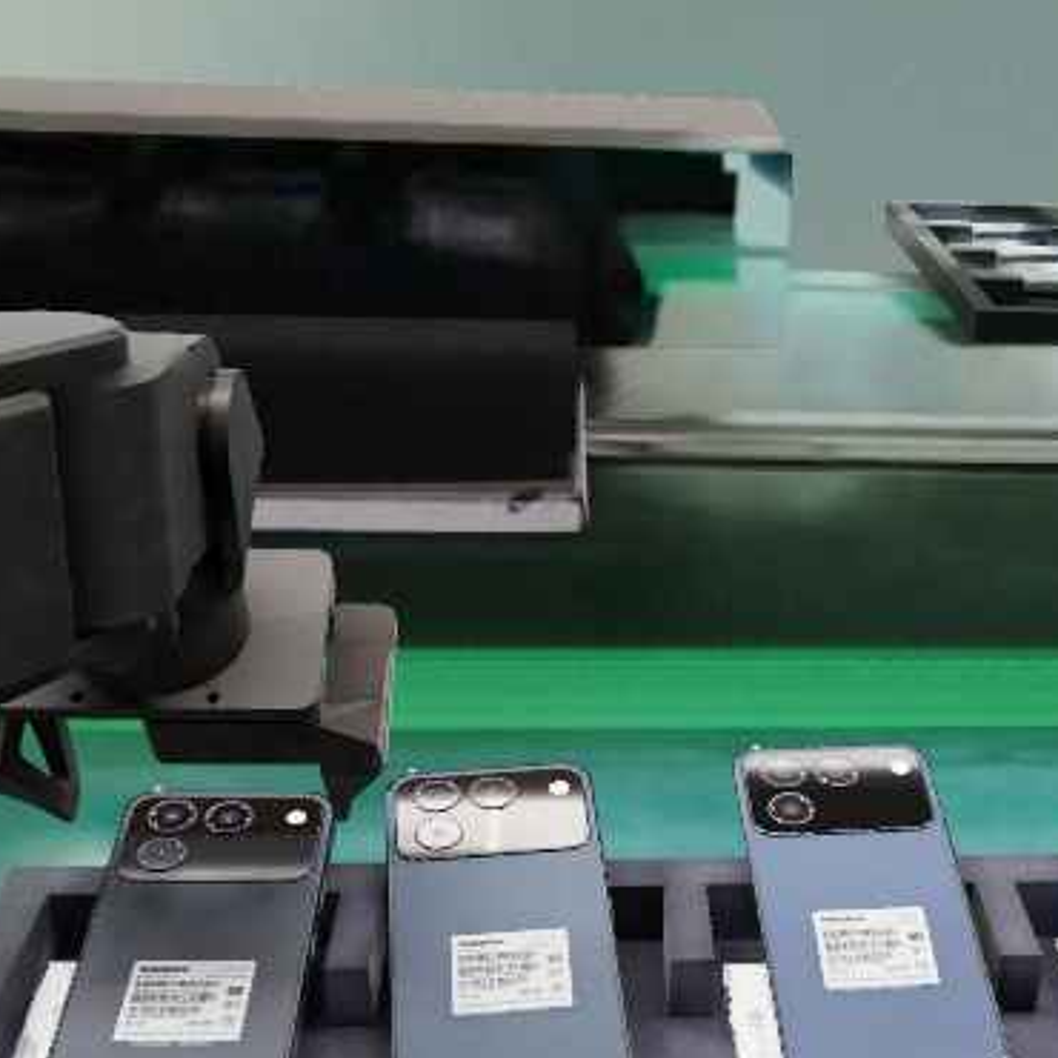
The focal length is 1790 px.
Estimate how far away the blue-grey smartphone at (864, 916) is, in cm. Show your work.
Real size ≈ 7.8 cm
Edge pixels: (761, 935), (968, 899)
Size in pixels = √((968 − 761)² + (935 − 899)²) = 210 px
Depth = focal length × real size / size in pixels = 1790 × 7.8 / 210 = 66.5 cm
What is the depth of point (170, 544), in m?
0.450
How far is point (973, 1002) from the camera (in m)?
0.618
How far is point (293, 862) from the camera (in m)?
0.642
